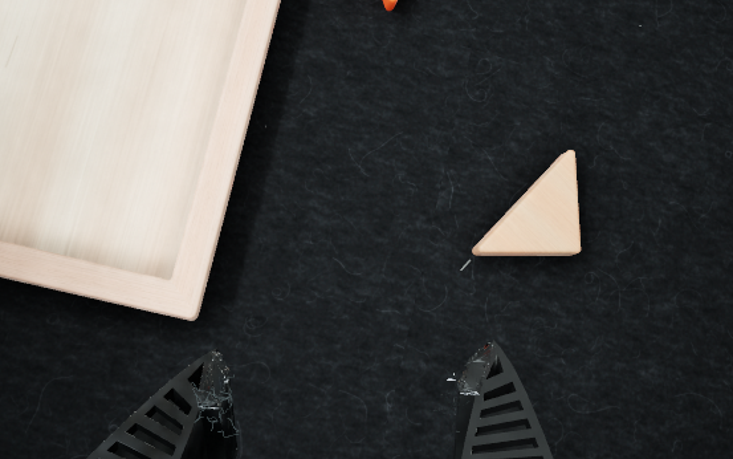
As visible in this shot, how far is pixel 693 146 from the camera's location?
10.72 inches

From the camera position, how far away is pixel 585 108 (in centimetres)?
26.8

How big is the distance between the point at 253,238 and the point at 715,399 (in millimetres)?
154

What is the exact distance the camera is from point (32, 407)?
0.740 feet

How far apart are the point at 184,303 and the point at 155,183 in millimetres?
38

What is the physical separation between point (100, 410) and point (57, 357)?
0.02 metres

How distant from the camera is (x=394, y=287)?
0.25m

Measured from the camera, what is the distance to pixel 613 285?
26.0cm

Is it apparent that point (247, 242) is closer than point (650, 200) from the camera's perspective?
Yes

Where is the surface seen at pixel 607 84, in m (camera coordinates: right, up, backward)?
(0.081, 0.048, -0.271)

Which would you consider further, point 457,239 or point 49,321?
point 457,239

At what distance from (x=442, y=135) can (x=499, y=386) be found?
14.5 centimetres

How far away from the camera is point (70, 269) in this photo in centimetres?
22.1

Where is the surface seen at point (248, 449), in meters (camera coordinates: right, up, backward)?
(-0.034, -0.063, -0.233)

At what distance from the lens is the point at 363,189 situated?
0.25 meters

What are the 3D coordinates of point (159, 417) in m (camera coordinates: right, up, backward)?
(-0.030, -0.028, -0.120)

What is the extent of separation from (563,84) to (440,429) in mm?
118

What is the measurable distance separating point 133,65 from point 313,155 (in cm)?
6.0

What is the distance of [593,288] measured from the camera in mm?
258

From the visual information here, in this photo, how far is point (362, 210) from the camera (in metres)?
0.25
